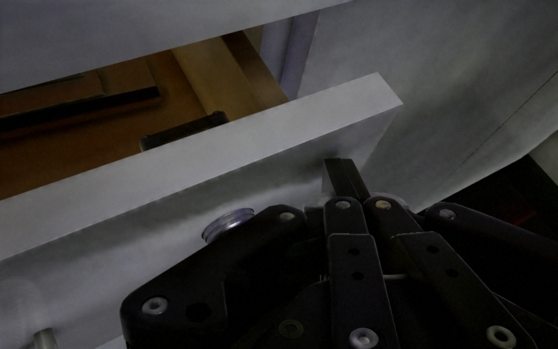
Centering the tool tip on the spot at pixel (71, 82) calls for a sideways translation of 14.9 centimetres to the left.
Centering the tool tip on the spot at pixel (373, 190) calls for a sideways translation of 11.8 centimetres to the right.
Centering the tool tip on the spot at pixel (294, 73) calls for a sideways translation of 1.1 centimetres to the left.
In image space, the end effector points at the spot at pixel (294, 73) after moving up.
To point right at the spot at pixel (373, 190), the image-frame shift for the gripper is down.
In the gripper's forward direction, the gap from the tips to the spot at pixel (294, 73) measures 9.4 centimetres.
